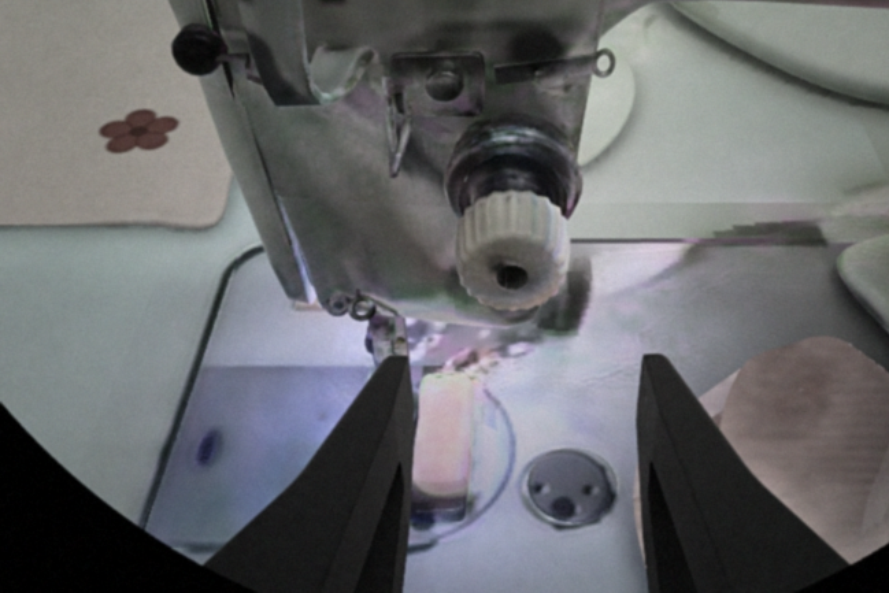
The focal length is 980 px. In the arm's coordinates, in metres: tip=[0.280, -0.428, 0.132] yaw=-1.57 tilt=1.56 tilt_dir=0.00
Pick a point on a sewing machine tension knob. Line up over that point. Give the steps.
Sewing machine tension knob: pixel (502, 255)
Spot straight below the gripper: below the picture
Offset right in the picture ≈ -0.004 m
Offset up in the picture ≈ 0.021 m
Picture right, in the arm's axes = (cos(yaw), sin(yaw)) = (cos(-1.57), sin(-1.57)) = (0.001, -1.000)
Picture up, in the arm's axes = (-sin(yaw), cos(yaw)) = (1.000, 0.001)
Move = offset right × picture right + offset up × picture up = -0.004 × (0.001, -1.000) + 0.021 × (1.000, 0.001) = (0.021, 0.004) m
New position = tip + move = (0.280, -0.428) + (0.021, 0.004) = (0.301, -0.424) m
Length of the move = √(0.021² + 0.004²) = 0.021 m
Lined up already (within 0.02 m)? 0.021 ≥ 0.02, so no
